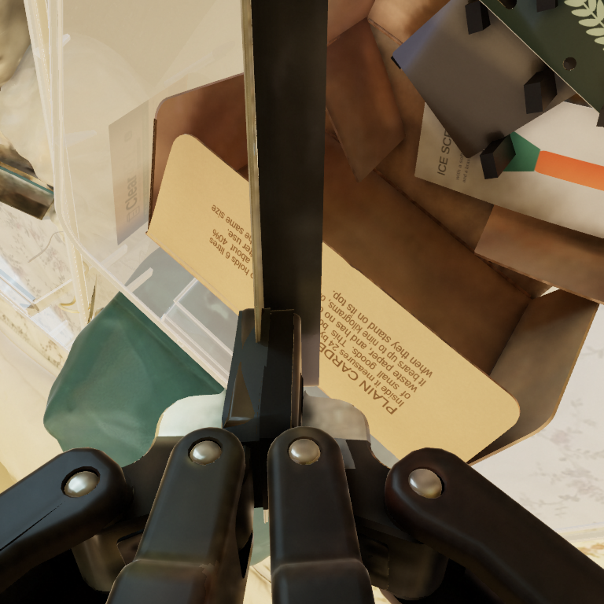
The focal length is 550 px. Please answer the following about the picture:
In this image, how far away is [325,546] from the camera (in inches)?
2.86

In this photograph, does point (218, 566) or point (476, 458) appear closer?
point (218, 566)

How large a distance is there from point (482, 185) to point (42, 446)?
53.97 inches

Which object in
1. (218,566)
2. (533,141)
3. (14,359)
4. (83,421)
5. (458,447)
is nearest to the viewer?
(218,566)

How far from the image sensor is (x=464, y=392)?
32.4cm

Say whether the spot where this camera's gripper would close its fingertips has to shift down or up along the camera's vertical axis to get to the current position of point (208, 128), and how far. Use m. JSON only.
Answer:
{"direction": "up", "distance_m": 0.138}

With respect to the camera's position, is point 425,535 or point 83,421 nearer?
point 425,535

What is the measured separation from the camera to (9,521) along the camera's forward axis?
0.250ft

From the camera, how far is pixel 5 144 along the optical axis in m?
0.662

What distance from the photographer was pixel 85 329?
1.738 feet

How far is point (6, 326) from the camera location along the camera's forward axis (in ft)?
4.658

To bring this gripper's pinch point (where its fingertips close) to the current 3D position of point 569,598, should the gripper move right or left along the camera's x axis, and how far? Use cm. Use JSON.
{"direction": "right", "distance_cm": 4.0}

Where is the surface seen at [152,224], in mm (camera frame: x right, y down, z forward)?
(-109, -56, 401)

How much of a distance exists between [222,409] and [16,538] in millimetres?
38

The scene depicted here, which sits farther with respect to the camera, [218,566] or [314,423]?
[314,423]

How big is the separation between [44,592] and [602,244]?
45.0 cm

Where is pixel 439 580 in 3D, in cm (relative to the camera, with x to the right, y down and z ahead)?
(2.2, 4.4, 8.8)

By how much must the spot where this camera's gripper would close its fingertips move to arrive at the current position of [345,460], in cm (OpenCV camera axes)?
(1.5, 1.7, -3.9)

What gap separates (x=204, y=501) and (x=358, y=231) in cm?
40.9

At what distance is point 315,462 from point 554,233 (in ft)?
1.375

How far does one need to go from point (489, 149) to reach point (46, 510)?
0.394 metres

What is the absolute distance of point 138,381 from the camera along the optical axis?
486mm

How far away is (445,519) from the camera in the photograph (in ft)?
0.251

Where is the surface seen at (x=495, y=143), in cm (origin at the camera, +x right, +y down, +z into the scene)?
(14.3, -11.7, 40.8)

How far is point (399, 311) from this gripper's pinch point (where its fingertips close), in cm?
20.5

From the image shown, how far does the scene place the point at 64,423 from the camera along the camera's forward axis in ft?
1.546

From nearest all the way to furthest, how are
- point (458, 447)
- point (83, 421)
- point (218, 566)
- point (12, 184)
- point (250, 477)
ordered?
1. point (218, 566)
2. point (250, 477)
3. point (458, 447)
4. point (83, 421)
5. point (12, 184)
